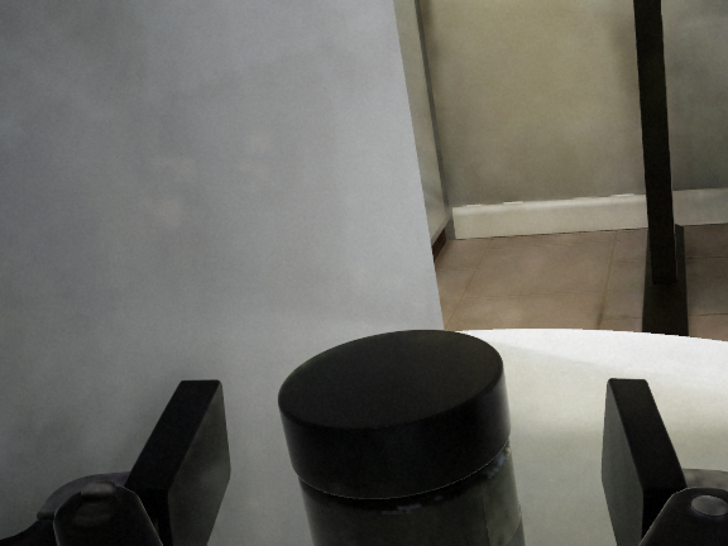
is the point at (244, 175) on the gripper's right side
Nope.

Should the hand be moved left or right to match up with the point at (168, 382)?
Hmm, left.

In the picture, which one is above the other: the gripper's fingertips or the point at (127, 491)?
The gripper's fingertips appear above the point at (127, 491) in the picture.

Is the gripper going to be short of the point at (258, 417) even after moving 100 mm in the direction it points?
Nope.

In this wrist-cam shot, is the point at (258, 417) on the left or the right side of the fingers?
My answer: left.

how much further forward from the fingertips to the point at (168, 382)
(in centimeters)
3.2 cm from the fingertips.

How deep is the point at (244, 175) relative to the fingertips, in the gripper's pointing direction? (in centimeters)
Around 9.0 cm forward.

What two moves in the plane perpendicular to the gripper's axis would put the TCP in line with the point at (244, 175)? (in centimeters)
It's 4.8 cm left and 1.9 cm up.

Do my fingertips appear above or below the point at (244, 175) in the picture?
The fingertips appear below the point at (244, 175) in the picture.

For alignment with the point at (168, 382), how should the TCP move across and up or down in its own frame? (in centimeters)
To line the gripper up with the point at (168, 382) in its own frame, it should move 5.6 cm left and 1.2 cm down.

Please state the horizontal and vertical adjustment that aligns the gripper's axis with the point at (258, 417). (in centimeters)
The gripper should go 4.4 cm left and 4.0 cm down.

